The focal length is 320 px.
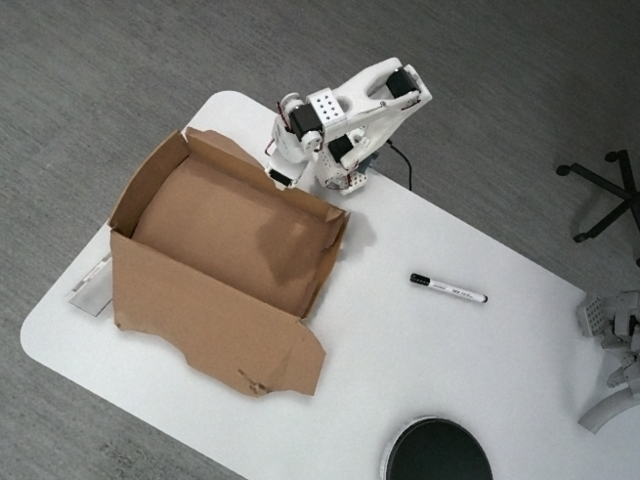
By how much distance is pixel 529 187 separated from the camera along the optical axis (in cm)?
177.1

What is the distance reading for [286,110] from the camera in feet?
1.223

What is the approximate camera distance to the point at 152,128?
1.309 metres

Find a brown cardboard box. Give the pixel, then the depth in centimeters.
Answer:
(227, 276), 50.9 centimeters

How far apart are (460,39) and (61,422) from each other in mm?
2584

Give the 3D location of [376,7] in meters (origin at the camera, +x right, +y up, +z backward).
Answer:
(0.294, 1.297, -1.861)

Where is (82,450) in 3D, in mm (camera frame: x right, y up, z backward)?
(-769, -675, -947)

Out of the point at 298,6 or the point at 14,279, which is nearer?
the point at 14,279

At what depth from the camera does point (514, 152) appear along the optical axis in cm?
181.5

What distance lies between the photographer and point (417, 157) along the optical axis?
5.372 ft

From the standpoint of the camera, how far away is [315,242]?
56.7cm

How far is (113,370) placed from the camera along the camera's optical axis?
0.431 m

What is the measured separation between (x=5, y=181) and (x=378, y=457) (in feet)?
4.960

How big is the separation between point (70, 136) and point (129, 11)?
70.2 centimetres

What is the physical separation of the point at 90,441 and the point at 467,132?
6.834ft

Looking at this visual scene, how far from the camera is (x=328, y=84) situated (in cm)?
162.2

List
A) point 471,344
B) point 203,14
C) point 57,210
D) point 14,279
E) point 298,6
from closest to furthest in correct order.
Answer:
point 471,344
point 14,279
point 57,210
point 203,14
point 298,6

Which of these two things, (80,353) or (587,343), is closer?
(80,353)
